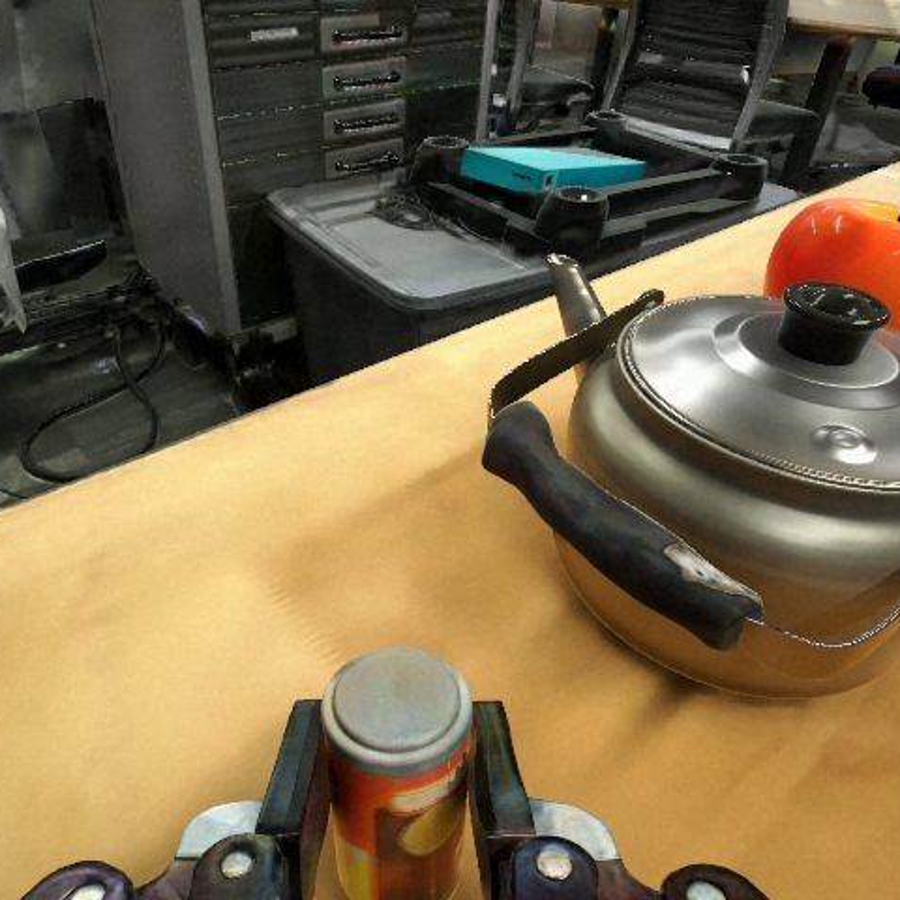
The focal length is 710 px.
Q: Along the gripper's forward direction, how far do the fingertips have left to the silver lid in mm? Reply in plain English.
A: Close to 46 millimeters.
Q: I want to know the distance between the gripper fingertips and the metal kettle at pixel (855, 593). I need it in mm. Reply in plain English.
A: I estimate 109 millimeters.
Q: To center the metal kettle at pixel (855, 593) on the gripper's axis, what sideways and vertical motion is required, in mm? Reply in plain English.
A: In the gripper's frame, pointing the fingers straight at the metal kettle at pixel (855, 593) calls for a shift of 104 millimeters to the right and 21 millimeters up.
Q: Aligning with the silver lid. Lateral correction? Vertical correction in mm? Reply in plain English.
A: The offset is 117 millimeters to the right and 65 millimeters up.
